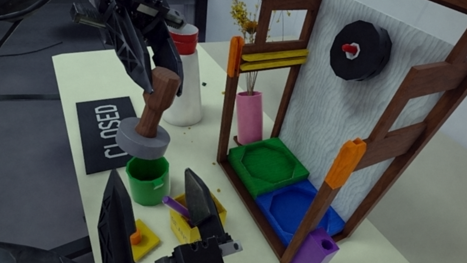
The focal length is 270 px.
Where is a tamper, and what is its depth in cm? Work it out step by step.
Position in the image: (137, 135)
Endpoints: (134, 156), (171, 70)
Span in pixels = √((171 − 134)² + (156 − 70)²) = 94 px
Actual span ≈ 8.2 cm
Distance = focal length × actual span ÷ span in pixels = 270 × 8.2 ÷ 94 = 23.6 cm
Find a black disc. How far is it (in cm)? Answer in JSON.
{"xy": [340, 63], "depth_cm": 31.4}
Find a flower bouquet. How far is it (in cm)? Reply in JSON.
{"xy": [250, 29], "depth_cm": 51.0}
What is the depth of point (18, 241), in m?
1.112
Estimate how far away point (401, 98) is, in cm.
20.5
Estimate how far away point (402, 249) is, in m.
0.413
